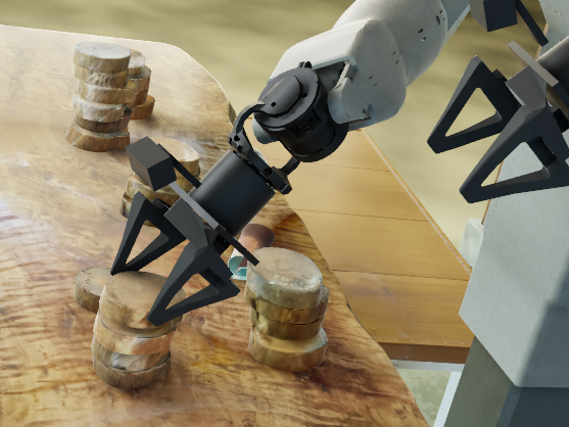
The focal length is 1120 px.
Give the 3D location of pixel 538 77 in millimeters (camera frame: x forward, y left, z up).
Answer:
(831, -185, 99)

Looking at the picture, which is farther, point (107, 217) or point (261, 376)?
point (107, 217)

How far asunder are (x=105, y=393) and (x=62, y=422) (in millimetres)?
59

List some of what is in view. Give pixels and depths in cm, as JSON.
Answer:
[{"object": "wood slice", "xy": [297, 284], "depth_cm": 105.2}]

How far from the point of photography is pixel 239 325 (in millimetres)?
1122

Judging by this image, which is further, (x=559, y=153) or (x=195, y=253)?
(x=195, y=253)

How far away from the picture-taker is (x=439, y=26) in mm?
1189

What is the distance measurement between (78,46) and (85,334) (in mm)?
505

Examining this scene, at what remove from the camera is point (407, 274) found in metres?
2.041

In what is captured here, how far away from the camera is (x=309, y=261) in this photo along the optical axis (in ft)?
3.598

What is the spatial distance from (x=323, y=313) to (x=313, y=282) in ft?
0.132

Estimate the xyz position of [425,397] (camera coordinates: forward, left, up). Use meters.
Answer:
(2.688, -0.335, -0.440)

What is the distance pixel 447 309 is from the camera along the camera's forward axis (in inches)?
76.87

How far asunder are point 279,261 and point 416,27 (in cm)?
27.5

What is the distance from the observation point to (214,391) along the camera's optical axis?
1.007m

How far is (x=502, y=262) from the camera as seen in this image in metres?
1.379

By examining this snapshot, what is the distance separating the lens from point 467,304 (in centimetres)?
144.9

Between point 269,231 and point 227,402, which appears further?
point 269,231
